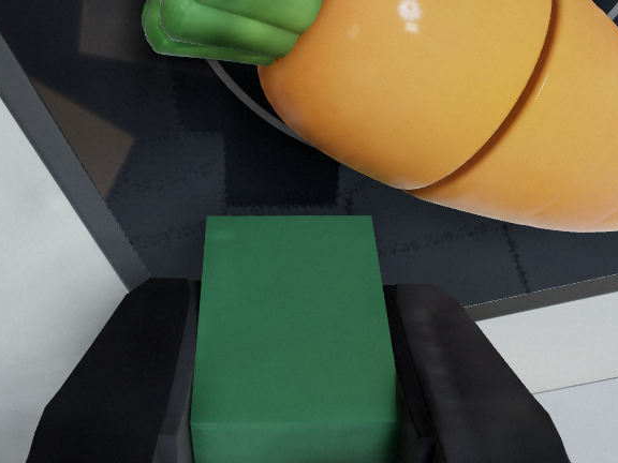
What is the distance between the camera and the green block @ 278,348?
Around 10.1 cm.
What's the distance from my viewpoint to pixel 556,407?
Around 19.7 cm.
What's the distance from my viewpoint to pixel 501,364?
Around 9.9 cm.
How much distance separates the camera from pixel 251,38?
Around 9.0 cm.
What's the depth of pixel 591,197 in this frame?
Around 10.7 cm.
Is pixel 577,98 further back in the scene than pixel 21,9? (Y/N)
N.
